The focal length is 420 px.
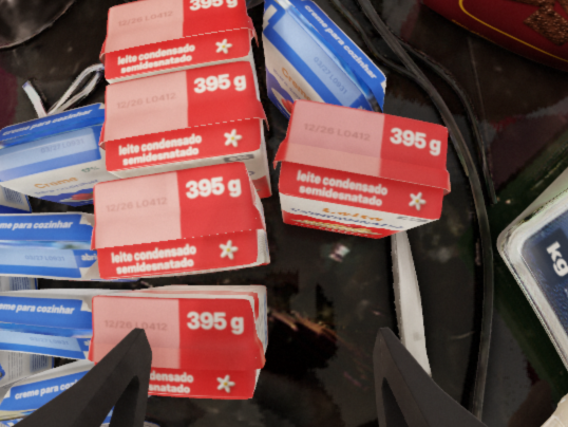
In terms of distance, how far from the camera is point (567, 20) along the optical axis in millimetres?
216

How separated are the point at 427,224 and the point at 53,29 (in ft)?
1.100

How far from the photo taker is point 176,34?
0.166 meters

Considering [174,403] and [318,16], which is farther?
[174,403]

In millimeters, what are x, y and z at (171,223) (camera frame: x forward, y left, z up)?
(159, 43, -4)

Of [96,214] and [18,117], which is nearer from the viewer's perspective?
[96,214]

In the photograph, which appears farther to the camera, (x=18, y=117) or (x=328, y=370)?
(x=18, y=117)

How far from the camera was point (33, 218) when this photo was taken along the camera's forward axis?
0.192 meters

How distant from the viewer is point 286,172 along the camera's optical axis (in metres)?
0.161

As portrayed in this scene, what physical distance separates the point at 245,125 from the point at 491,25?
216 mm

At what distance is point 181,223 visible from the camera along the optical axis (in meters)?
0.159

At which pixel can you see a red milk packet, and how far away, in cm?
(402, 181), 15.8 cm

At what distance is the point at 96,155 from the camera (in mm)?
194

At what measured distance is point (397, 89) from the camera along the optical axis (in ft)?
0.932

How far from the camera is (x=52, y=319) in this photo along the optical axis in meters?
0.183

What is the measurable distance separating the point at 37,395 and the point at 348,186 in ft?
0.617

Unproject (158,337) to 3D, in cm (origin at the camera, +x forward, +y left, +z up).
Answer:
(15.4, 4.8, -4.9)

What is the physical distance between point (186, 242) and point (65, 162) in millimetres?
87
